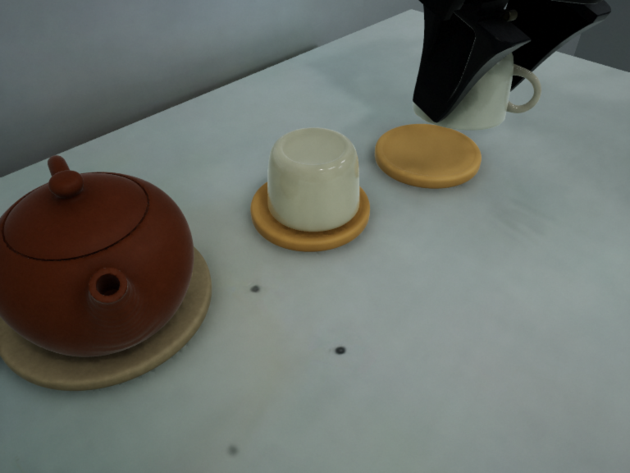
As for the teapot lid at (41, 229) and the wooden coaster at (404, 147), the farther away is the wooden coaster.
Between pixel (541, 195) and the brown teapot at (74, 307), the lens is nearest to the brown teapot at (74, 307).
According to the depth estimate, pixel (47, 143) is 38 cm from the camera.
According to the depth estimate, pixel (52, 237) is 20 cm from the camera.
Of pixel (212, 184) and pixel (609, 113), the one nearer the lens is pixel (212, 184).
